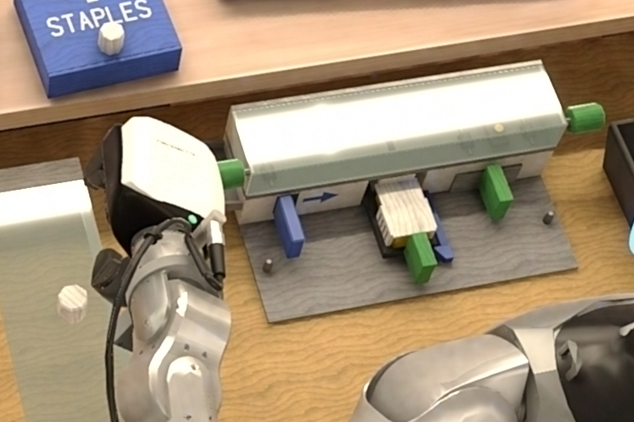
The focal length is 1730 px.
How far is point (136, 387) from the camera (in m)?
1.084
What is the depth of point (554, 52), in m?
1.611
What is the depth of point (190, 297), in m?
1.103
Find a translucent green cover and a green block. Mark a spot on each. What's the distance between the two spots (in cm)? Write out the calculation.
Translucent green cover: at (331, 141), depth ≈ 142.7 cm
Green block: at (501, 195), depth ≈ 147.0 cm
Gap in the image plane ≈ 15.4 cm
Depth gap = 147.0 - 142.7 = 4.3 cm
Distance = √(gap in the image plane² + depth gap²) = √(15.4² + 4.3²) = 16.0 cm
